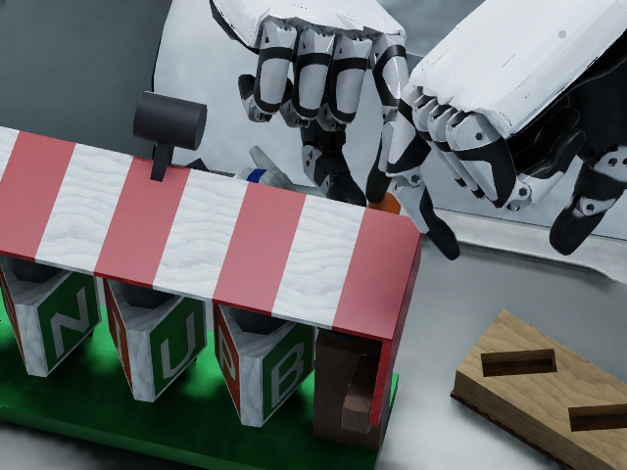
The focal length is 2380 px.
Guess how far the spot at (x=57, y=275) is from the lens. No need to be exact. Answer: 115 cm
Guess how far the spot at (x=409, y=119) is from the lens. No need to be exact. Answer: 102 cm
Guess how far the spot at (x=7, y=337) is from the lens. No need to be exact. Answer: 124 cm
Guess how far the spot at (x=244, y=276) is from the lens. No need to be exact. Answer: 109 cm
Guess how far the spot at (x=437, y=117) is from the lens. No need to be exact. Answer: 98 cm
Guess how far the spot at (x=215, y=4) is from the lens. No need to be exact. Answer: 120 cm
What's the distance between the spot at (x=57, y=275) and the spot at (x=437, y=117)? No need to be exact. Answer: 25 cm
